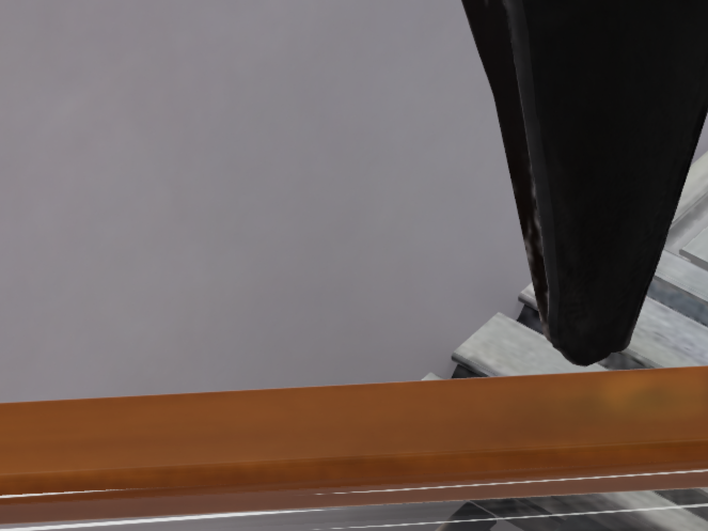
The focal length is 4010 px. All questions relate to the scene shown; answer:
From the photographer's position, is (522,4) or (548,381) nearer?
(522,4)

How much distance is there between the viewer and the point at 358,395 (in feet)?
2.182

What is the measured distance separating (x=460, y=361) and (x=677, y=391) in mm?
432

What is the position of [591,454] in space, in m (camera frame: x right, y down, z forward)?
(0.039, 0.031, 0.654)

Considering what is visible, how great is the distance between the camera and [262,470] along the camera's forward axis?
2.146 feet

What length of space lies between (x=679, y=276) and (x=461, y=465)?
1.532 feet

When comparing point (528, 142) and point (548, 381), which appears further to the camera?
point (548, 381)

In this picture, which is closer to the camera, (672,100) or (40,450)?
(672,100)

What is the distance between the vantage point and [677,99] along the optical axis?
1.955 ft

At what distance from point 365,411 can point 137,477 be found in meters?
0.040

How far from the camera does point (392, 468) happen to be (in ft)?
2.146

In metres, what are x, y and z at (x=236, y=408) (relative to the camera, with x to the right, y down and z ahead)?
(-0.019, 0.024, 0.664)

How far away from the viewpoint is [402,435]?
658 millimetres

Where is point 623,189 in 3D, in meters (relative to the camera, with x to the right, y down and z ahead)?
(0.040, -0.011, 0.590)

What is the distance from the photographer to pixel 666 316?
3.617ft

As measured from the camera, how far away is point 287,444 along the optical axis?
2.155 feet

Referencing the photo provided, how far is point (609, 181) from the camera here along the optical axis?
587 mm

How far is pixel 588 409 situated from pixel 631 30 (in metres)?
0.095

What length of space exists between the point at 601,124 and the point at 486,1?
0.027 m

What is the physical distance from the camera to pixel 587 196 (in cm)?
58.4
